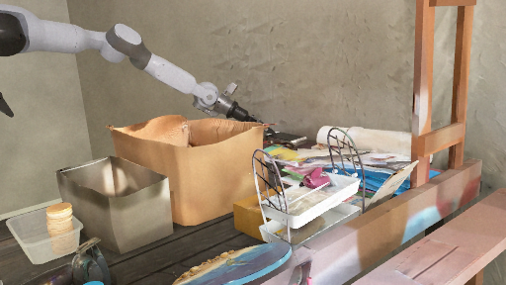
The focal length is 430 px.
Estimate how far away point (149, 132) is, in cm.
126.3
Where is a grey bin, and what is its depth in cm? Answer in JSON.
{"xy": [139, 206], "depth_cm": 86.5}
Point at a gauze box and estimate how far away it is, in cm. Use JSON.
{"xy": [383, 195], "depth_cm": 90.4}
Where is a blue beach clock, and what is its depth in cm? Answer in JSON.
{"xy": [243, 264], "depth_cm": 67.5}
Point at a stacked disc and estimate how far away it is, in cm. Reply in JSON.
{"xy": [58, 210], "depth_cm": 85.5}
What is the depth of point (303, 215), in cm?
73.7
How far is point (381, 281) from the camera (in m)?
0.69
